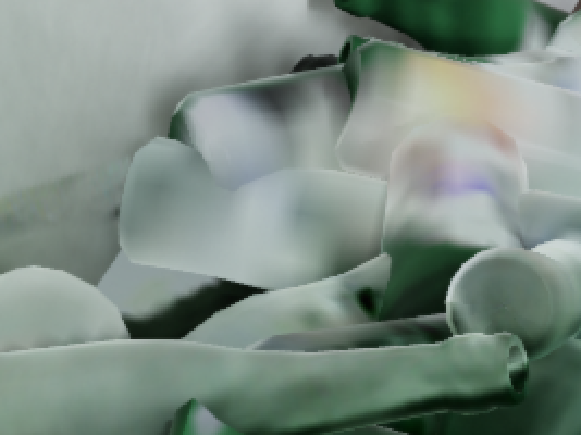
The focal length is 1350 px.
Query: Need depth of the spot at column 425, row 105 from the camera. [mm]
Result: 632 millimetres
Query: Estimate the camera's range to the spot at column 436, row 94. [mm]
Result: 634 millimetres
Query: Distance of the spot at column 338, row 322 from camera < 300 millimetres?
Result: No
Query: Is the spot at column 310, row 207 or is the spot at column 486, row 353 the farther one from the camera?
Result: The spot at column 310, row 207
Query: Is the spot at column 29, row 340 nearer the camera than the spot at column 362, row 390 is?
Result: No
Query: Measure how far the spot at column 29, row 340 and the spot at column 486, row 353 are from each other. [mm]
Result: 220 millimetres
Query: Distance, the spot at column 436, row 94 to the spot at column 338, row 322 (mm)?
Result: 168 millimetres
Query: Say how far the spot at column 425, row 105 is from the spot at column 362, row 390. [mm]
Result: 306 millimetres
